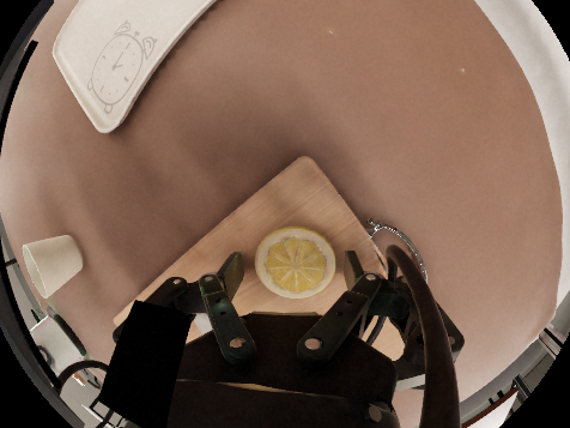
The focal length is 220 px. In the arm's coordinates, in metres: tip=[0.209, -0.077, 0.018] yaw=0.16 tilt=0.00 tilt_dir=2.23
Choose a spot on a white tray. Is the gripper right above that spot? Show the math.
White tray: at (144, 14)
Spot straight below the gripper: (296, 253)
Error right in the image ≈ -0.146 m
Error up in the image ≈ 0.254 m
Image right, in the arm's axes = (cos(yaw), sin(yaw)) = (cos(0.16), sin(0.16)) = (0.987, 0.159)
Image up, in the arm's axes = (-sin(yaw), cos(yaw)) = (-0.159, 0.987)
Move = error right × image right + error up × image up = -0.146 × (0.987, 0.159) + 0.254 × (-0.159, 0.987) = (-0.184, 0.227) m
Target = tip + move = (0.209, -0.077) + (-0.184, 0.227) = (0.025, 0.150) m
Distance to move = √((-0.184)² + 0.227²) = 0.292 m
Lined up (within 0.02 m)? 0.292 ≥ 0.02, so no
